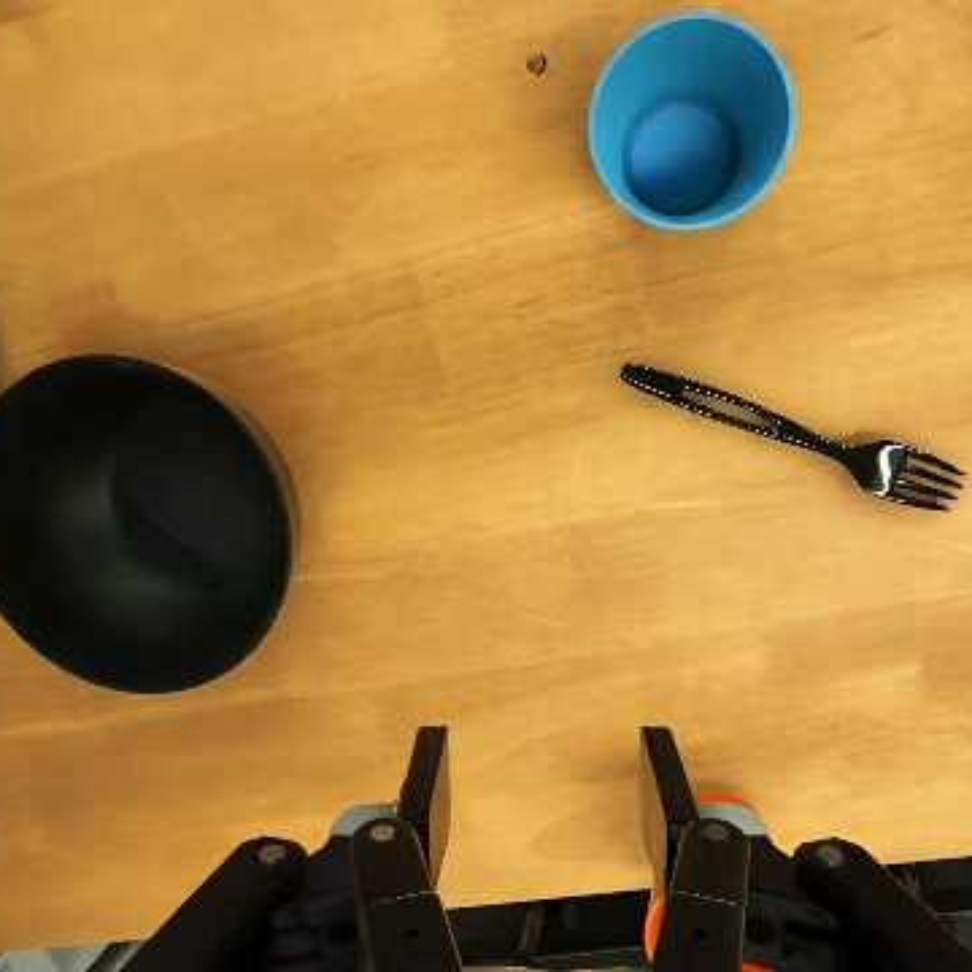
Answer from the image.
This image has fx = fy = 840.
how wide the blue cup at pixel (703,117) is?
A) 0.077 meters
B) 0.139 meters
Answer: A)
